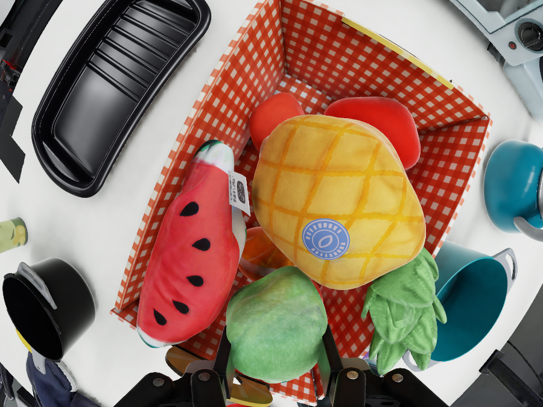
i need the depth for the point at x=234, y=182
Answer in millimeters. about 132mm
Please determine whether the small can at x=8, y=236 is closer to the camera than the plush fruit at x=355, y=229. nope
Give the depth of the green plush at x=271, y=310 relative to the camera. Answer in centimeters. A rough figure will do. about 12cm
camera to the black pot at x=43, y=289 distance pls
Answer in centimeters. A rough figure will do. about 17cm
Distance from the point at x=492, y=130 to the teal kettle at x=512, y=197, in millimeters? about 93mm
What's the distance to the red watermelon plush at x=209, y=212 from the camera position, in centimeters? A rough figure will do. about 14cm
